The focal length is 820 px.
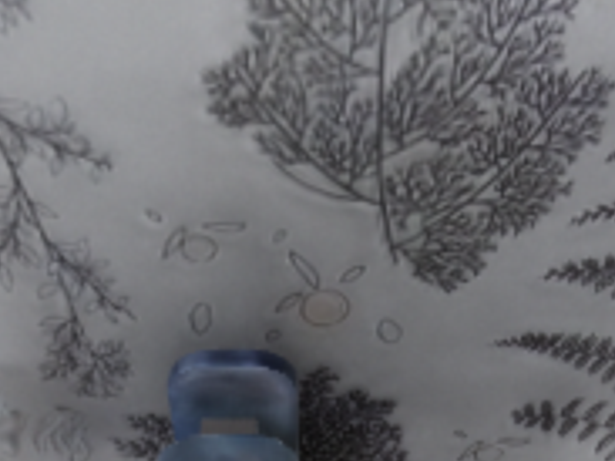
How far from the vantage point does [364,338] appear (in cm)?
15.3

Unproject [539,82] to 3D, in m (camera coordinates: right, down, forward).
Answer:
(0.034, -0.021, 0.121)

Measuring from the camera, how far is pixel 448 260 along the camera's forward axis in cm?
14.2

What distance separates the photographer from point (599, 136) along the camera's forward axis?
12.7 cm

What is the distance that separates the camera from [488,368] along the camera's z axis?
159mm

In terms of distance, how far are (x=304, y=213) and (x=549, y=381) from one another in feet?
0.211

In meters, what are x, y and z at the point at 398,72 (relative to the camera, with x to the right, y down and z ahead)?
(0.013, -0.023, 0.119)

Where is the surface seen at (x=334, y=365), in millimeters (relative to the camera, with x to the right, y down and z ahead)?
(5, 26, 158)

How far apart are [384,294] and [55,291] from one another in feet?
0.192

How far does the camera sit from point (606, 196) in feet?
0.439

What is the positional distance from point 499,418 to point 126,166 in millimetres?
93

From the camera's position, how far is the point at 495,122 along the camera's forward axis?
0.125 metres

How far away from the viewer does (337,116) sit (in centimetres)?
12.4

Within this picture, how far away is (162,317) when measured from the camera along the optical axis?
0.490 ft

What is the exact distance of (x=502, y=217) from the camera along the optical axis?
136 mm
